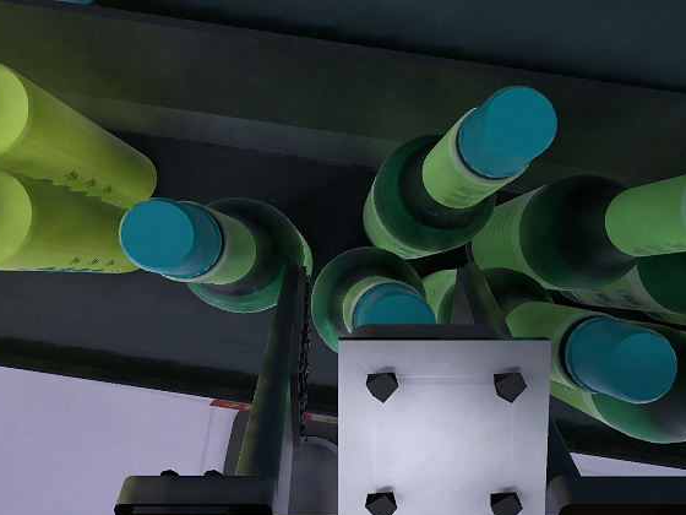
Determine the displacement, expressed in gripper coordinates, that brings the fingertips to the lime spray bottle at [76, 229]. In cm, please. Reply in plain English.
You'd move 12.1 cm left, 1.1 cm down and 6.8 cm forward.
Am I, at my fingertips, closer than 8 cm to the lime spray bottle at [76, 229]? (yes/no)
No
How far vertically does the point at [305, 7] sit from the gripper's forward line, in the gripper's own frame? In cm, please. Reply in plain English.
Shift 7.5 cm up to line up.
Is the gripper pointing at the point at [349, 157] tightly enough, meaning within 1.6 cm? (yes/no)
No
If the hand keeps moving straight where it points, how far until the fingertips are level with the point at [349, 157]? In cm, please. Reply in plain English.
Something like 18.9 cm.
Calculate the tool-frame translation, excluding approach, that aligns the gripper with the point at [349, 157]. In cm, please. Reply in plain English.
The alignment correction needed for the point at [349, 157] in the gripper frame is 0.6 cm left and 2.6 cm down.
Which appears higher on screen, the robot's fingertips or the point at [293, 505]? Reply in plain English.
The robot's fingertips are higher in the picture.
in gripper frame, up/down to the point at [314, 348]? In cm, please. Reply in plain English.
Offset is 13.0 cm down.
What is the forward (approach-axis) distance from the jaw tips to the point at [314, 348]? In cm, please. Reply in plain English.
Around 14.0 cm forward.
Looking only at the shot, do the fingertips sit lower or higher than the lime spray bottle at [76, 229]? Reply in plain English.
The fingertips are lower in the shot.
